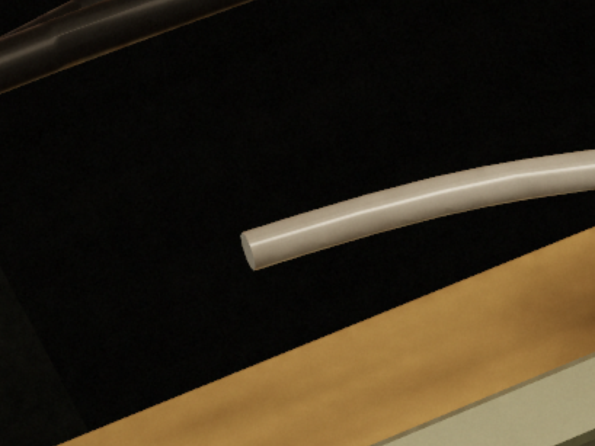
In this image, the depth of the spot at (x=200, y=352) is roughly 1.9 meters.
In this image, the depth of the spot at (x=93, y=339) is roughly 1.9 meters.
In this image, the depth of the spot at (x=389, y=284) is roughly 1.9 meters.
